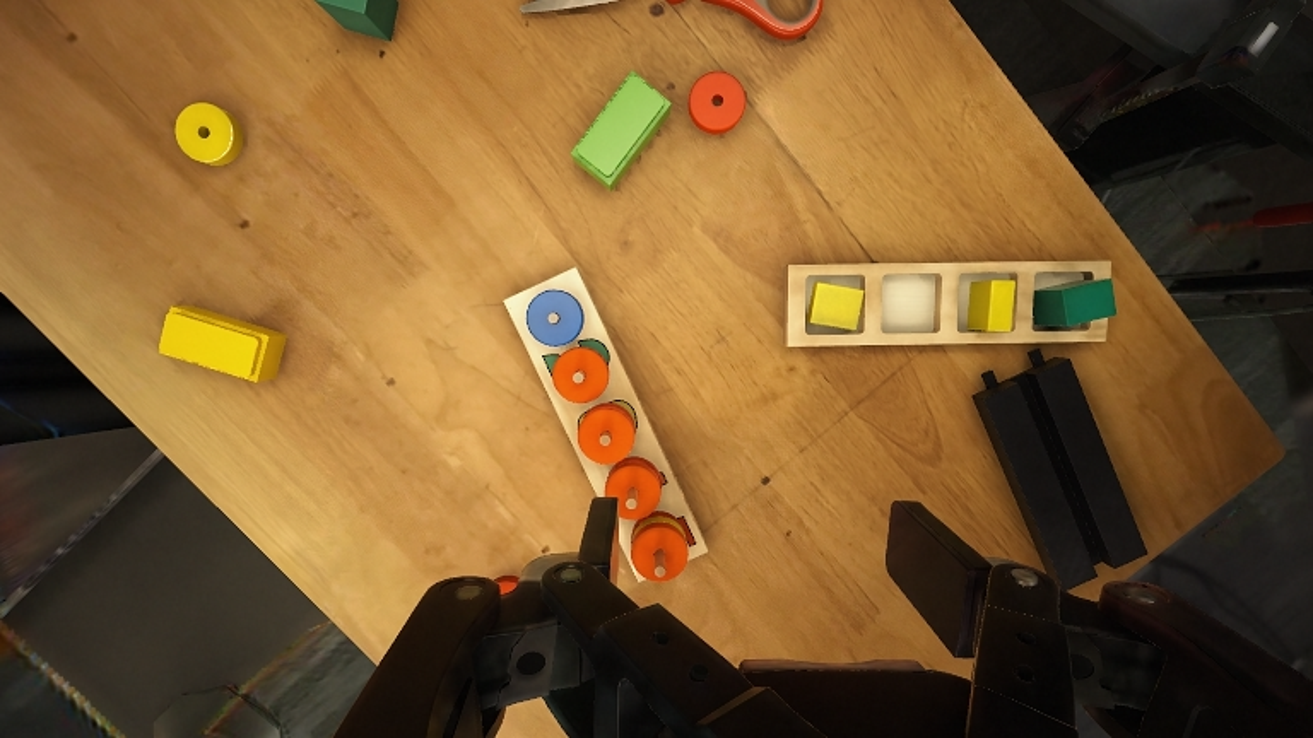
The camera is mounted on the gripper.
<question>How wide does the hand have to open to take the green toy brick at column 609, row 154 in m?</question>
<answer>0.034 meters</answer>
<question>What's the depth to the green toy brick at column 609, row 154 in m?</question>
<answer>0.354 meters</answer>
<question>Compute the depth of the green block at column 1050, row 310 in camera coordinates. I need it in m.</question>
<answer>0.370 meters</answer>
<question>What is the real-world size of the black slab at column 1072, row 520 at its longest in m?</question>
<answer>0.151 meters</answer>
